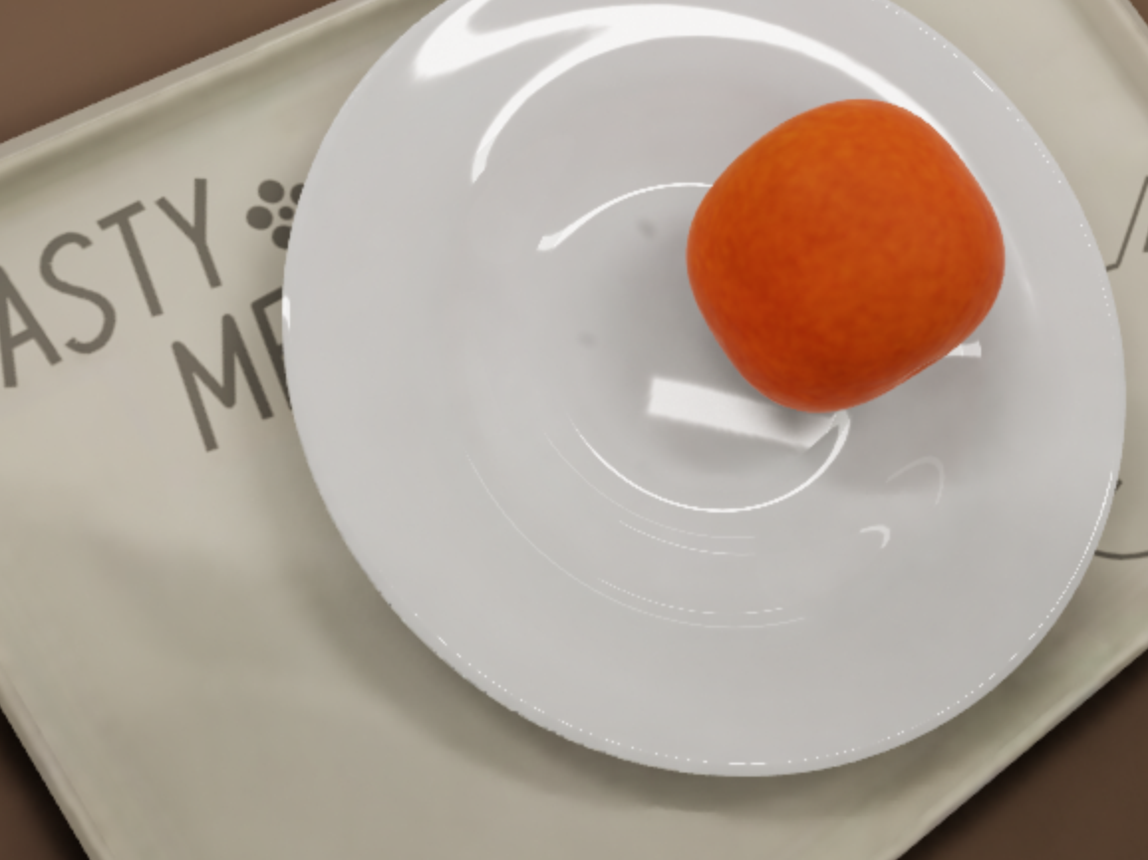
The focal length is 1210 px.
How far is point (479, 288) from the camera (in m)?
0.31
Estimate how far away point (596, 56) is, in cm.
33.0
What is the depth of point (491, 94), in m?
0.32
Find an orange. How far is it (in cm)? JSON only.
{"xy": [783, 257], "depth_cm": 27.7}
